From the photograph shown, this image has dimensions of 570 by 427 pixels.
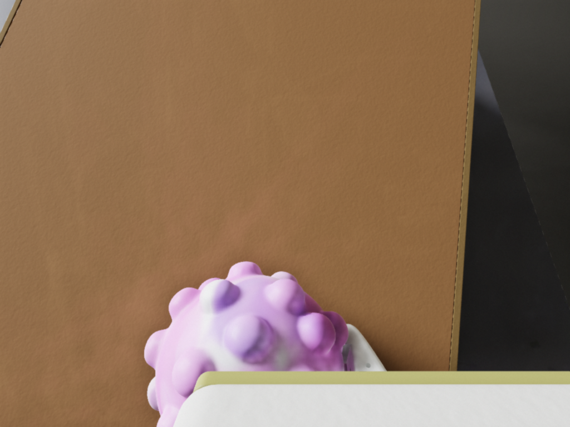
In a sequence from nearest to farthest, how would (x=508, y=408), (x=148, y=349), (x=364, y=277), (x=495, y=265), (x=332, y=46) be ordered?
(x=508, y=408) → (x=148, y=349) → (x=364, y=277) → (x=332, y=46) → (x=495, y=265)

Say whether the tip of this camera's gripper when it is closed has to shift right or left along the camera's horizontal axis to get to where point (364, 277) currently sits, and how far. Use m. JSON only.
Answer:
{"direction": "right", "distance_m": 0.032}

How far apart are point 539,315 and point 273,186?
198 millimetres

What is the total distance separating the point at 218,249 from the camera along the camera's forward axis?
15.2 cm

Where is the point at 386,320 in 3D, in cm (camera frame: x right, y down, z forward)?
(4.2, 4.4, 14.5)

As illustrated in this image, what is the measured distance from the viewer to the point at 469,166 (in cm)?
16.2

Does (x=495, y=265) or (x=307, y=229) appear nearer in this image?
(x=307, y=229)

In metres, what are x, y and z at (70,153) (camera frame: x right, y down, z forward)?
(-0.099, -0.028, 0.164)

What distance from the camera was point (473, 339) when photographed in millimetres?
224

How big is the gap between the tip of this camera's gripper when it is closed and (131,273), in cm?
7.5

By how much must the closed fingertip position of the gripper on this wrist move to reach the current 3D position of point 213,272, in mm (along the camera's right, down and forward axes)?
(-32, -12, 33)

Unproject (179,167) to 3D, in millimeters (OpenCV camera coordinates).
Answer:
(-48, -21, 162)

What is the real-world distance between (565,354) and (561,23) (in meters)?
1.404

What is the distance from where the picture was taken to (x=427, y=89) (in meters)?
0.172

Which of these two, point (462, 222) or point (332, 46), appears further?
point (332, 46)

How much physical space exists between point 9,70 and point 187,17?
9.2 cm

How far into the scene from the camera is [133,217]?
156 millimetres

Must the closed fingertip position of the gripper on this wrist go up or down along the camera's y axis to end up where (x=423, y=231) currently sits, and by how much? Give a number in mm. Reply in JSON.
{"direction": "up", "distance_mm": 29}

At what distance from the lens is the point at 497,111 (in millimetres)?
266

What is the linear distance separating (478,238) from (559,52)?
129.4 centimetres

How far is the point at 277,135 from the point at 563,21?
149.5cm

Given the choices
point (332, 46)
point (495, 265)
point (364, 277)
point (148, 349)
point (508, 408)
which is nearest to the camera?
point (508, 408)

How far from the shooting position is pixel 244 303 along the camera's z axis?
98 millimetres

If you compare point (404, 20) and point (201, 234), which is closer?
point (201, 234)

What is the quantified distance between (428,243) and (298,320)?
0.082m

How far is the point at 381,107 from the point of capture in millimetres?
170

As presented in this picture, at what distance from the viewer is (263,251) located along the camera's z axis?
152mm
